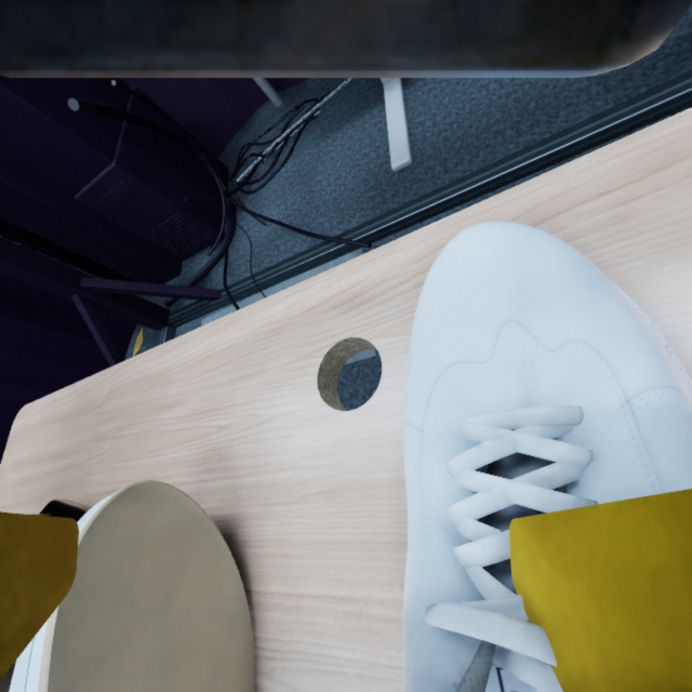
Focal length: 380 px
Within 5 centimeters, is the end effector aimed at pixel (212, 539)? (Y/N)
N.

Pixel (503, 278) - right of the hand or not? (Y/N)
Y.

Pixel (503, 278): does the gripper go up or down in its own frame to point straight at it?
Up.

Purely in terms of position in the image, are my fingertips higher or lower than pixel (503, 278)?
Lower.

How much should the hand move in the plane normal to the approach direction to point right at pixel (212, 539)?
7.0 centimeters left / 5.9 centimeters down.

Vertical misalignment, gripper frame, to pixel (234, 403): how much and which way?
1.9 centimeters up.

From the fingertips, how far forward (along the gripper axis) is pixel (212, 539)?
About 15.0 centimeters.

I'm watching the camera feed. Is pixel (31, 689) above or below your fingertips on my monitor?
Below.

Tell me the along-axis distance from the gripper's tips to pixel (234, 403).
About 20.9 centimeters.

